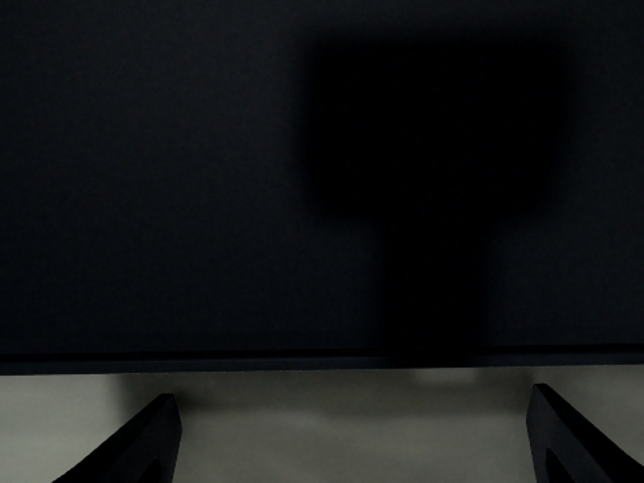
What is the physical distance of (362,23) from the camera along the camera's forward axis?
8.7 centimetres

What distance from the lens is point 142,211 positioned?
0.335ft

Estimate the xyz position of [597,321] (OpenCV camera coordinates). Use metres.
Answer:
(0.056, 0.016, 0.106)

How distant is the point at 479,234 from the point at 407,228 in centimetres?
1.4

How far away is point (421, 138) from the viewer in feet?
0.307

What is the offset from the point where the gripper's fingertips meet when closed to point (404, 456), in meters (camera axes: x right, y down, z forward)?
(0.014, 0.017, 0.008)

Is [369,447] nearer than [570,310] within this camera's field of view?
No

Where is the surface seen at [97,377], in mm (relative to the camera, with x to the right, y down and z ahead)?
(-55, 34, 140)

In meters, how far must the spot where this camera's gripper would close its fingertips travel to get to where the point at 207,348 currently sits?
0.043

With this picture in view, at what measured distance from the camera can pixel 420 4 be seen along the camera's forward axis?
0.085m

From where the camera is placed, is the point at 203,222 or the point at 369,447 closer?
the point at 203,222

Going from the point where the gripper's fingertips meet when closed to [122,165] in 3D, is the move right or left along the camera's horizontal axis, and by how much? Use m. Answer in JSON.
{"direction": "left", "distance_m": 0.043}

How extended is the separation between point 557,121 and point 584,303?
38 mm

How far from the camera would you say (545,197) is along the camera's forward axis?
9.6cm

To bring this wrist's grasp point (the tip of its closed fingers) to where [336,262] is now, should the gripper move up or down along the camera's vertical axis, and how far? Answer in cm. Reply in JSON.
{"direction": "up", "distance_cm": 3.8}

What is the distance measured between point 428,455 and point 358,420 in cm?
2.2

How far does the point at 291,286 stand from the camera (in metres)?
0.107

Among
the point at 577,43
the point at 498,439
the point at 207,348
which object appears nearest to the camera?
the point at 577,43

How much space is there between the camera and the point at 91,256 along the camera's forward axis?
0.350 ft

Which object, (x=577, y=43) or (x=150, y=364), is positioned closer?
(x=577, y=43)

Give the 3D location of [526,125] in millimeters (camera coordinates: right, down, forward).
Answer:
(35, -20, 91)

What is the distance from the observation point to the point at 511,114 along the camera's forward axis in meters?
0.091

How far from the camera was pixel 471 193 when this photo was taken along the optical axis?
9.7 centimetres

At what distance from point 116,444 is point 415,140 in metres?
0.085

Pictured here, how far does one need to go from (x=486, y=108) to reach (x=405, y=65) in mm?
16

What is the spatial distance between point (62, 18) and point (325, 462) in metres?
0.119

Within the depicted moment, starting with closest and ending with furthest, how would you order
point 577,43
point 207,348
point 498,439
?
point 577,43, point 207,348, point 498,439
